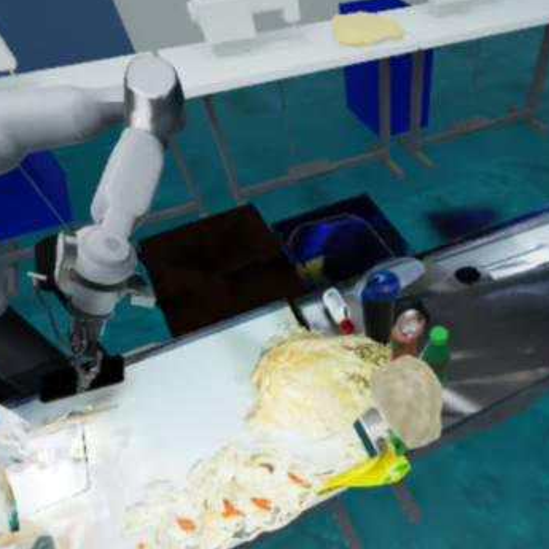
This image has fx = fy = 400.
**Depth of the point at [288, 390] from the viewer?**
76.3cm

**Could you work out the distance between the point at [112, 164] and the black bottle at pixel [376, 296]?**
50.3cm

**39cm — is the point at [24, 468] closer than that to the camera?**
no

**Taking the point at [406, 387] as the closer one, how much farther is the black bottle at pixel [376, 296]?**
25.0cm

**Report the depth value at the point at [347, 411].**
74.0cm

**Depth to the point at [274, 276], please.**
140.2cm

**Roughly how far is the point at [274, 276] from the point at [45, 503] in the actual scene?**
84.4cm

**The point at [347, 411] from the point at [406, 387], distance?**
22.5cm

